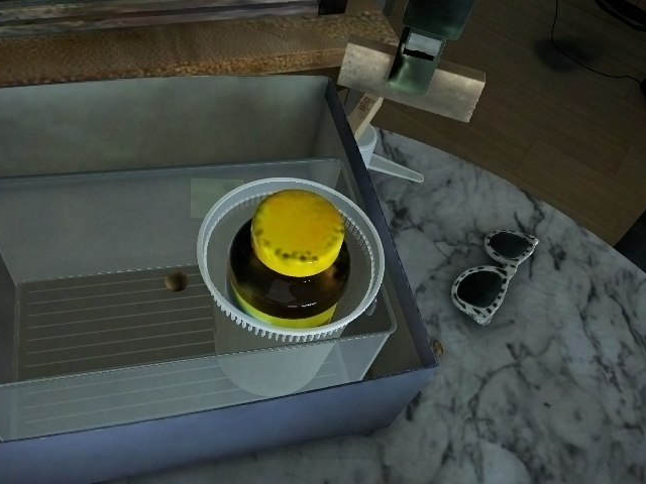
What's nearer the camera in this picture, pixel <295, 323> or the small plastic cup at <396, 169>?
(A) pixel <295, 323>
(B) the small plastic cup at <396, 169>
(A)

Estimate the distance between the camera and the sunglasses at <501, 240>.
(A) 1.291m
(B) 0.274m
(C) 2.800m
(D) 0.595m
(D)

Depth to the wooden block at <364, 74>, please.
(A) 0.338m
(B) 0.619m
(A)

depth from camera for pixel <208, 416>
(A) 0.193m
(B) 0.357m
(B)

If I'm looking through this camera, how far away is pixel <517, 416>?
(A) 0.285m
(B) 0.906m
(C) 0.508m
(C)

